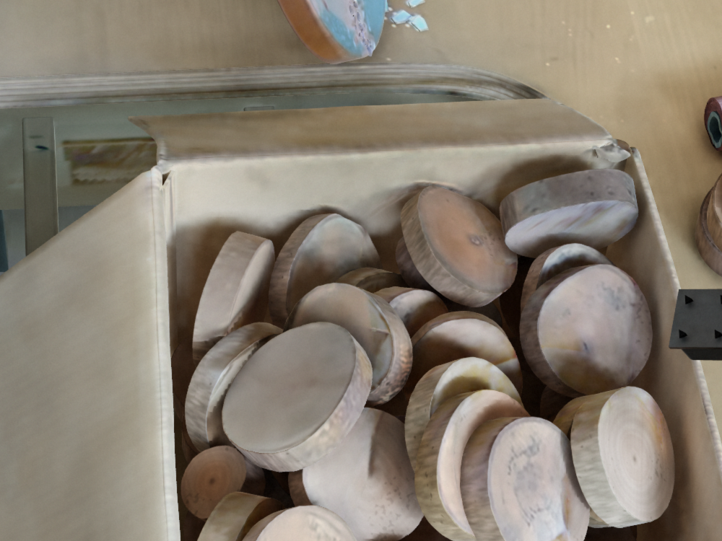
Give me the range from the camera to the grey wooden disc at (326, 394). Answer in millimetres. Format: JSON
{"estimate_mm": 1071}
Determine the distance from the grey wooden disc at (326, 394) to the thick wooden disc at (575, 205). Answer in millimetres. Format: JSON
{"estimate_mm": 176}
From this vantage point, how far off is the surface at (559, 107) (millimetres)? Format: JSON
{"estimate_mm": 1264}
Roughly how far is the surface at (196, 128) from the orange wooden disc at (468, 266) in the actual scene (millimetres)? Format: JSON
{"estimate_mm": 177}
